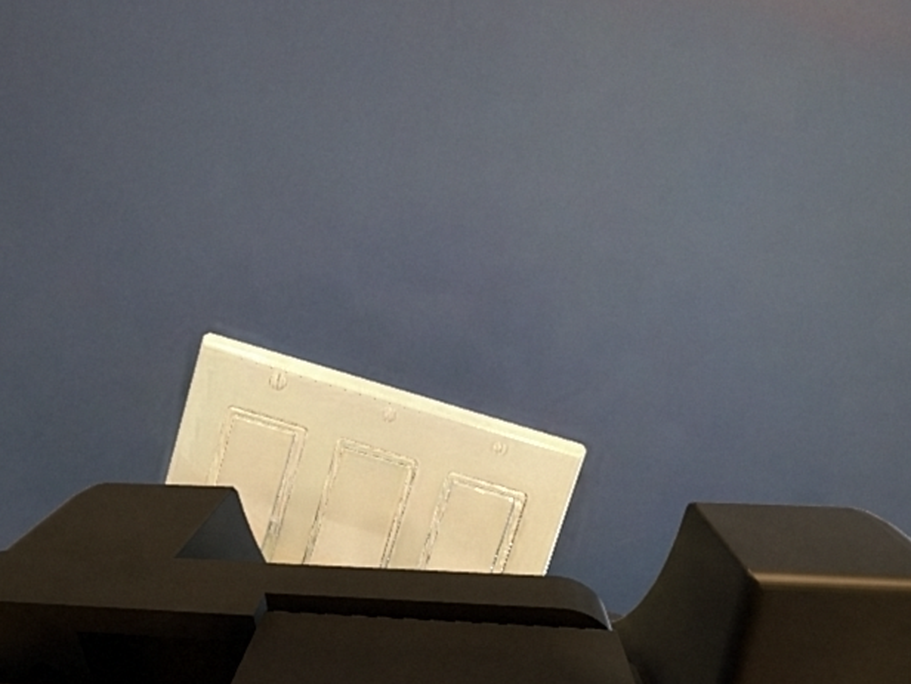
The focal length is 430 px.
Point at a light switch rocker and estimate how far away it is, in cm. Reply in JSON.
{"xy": [478, 538], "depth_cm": 17.2}
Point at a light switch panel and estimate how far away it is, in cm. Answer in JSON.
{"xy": [463, 436], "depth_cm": 17.1}
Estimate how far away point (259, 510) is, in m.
0.173
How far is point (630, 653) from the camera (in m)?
0.062
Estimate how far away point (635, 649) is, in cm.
6.1
